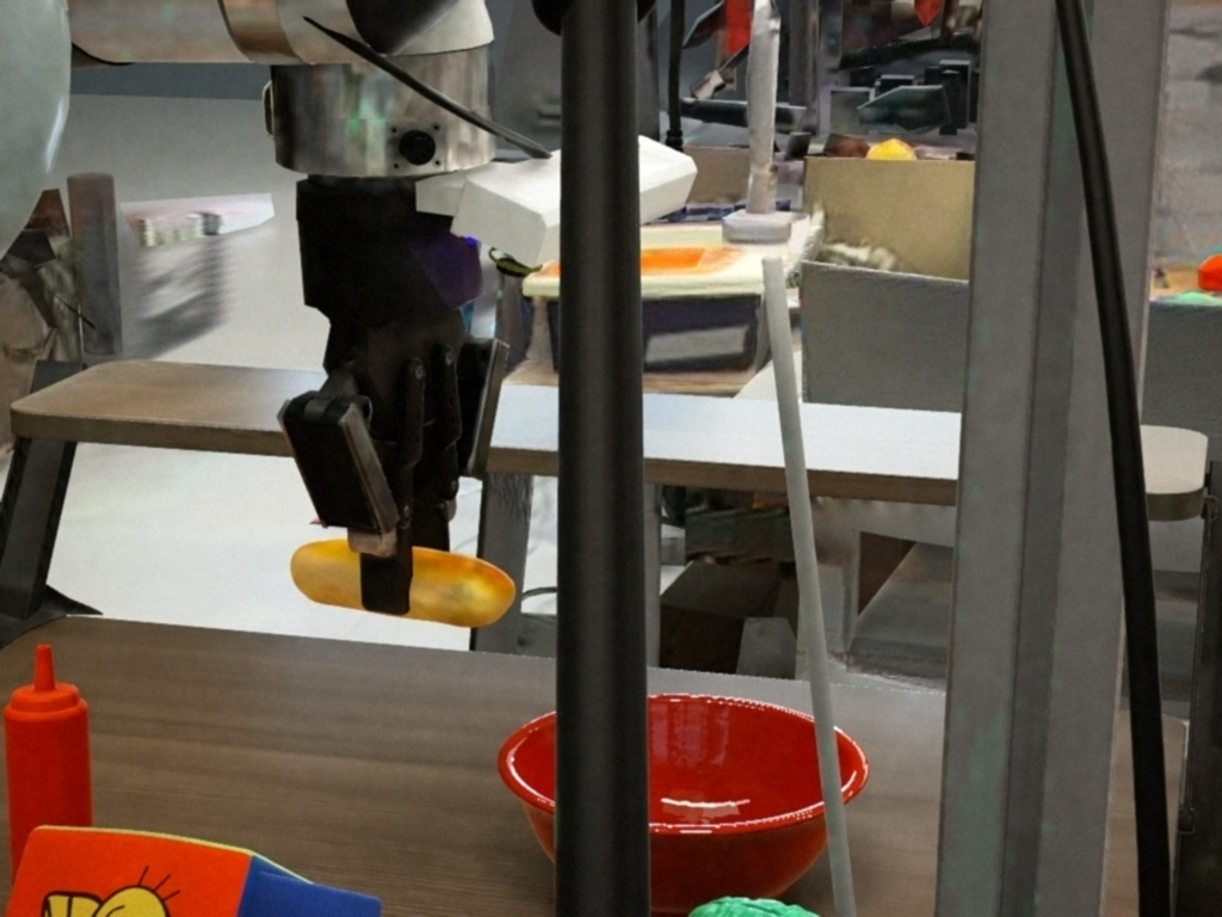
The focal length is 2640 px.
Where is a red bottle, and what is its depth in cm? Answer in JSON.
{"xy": [39, 754], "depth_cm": 109.2}
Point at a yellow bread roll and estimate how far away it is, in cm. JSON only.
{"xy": [434, 588], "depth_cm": 107.2}
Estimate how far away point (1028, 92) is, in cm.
57.8
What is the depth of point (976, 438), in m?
0.601
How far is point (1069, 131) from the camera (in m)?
0.590
